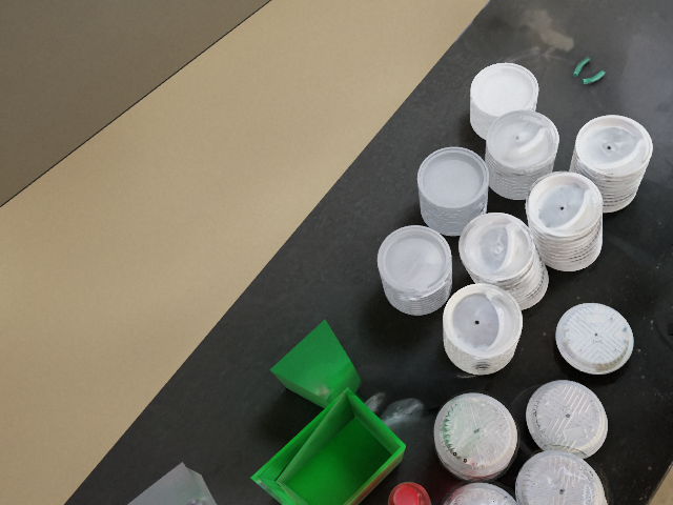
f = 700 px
[INFO] the green bin at pixel (x=340, y=459) observed depth: 1.60 meters
[INFO] camera depth of pixel (x=497, y=179): 1.74 meters
[INFO] distance from camera to pixel (x=633, y=140): 1.65 meters
[INFO] pixel (x=523, y=128) depth from viewpoint: 1.72 meters
[INFO] pixel (x=614, y=210) camera range: 1.74 meters
[INFO] sensor-to-pixel (x=311, y=364) distance: 1.55 meters
[INFO] pixel (x=522, y=183) depth: 1.71 meters
[INFO] line length the green bin at pixel (x=340, y=459) to pixel (x=311, y=364): 0.24 meters
